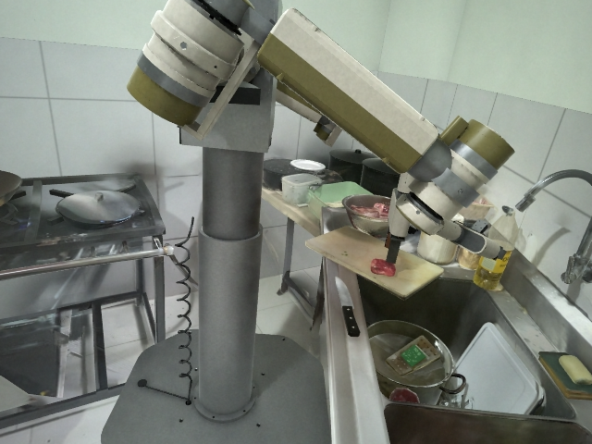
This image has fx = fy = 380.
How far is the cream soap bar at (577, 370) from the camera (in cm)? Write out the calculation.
True span ≈ 7.1 cm
Opposite edges: (565, 355), (587, 384)
Span in the image = √((587 - 565)² + (384 - 355)²) = 36 px
Distance from the camera = focal length × true span / span in the image = 380 × 7.1 / 36 = 74.9 cm
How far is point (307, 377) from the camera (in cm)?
126.3
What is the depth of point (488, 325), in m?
1.030
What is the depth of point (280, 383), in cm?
123.1
